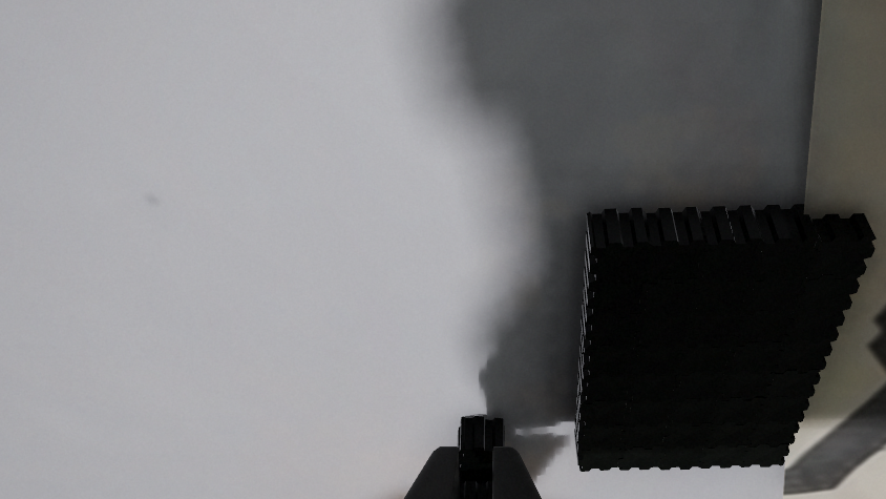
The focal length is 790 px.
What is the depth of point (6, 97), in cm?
8.1
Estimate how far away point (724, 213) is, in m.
0.09
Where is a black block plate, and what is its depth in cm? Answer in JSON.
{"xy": [734, 376], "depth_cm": 10.7}
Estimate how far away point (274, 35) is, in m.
0.08
